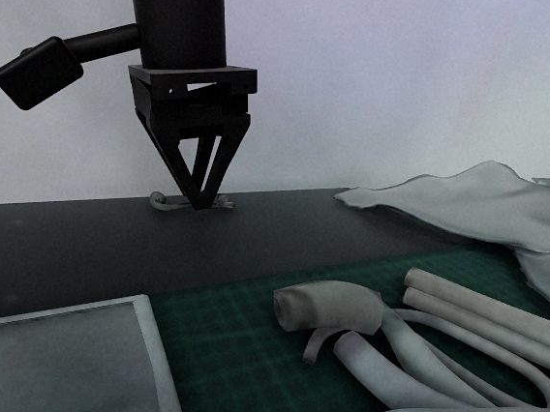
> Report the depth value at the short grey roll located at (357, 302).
From the viewpoint of this photo, the short grey roll located at (357, 302) is 0.15 metres away.
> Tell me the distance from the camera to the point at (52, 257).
By my estimate, the point at (52, 257) is 0.19 metres from the camera.
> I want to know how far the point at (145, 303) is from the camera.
The point at (145, 303) appears at a camera distance of 0.15 metres.
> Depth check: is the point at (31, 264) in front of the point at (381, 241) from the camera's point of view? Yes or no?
Yes
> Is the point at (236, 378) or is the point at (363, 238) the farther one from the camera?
Of the point at (236, 378) and the point at (363, 238), the one farther from the camera is the point at (363, 238).
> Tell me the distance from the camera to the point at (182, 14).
The camera sees the point at (182, 14) at a depth of 0.19 metres.
